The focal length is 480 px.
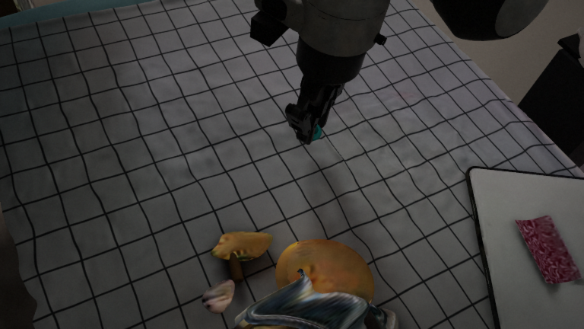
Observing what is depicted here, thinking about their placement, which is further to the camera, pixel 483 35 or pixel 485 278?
pixel 485 278

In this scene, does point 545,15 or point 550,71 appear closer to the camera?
point 550,71

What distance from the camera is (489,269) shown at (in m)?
0.579

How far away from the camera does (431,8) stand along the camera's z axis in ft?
6.411

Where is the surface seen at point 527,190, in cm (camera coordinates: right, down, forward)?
(32.3, 3.5, 65.6)

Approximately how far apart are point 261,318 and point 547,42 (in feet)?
6.284

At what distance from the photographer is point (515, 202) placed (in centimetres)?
64.2

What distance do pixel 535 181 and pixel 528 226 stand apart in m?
0.079

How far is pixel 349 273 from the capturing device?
48.0 cm

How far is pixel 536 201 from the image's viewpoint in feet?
2.121

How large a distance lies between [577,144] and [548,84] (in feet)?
0.400

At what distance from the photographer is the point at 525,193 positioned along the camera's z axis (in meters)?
0.652

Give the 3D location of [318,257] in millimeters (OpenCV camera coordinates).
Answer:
(27, 94, 480)

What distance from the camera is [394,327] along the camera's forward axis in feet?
1.683

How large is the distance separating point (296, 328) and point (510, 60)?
1.699 meters

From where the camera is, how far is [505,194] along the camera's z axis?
647 millimetres

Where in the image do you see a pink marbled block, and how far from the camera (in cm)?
(538,243), 60.8 cm

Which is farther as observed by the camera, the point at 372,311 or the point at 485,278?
the point at 485,278
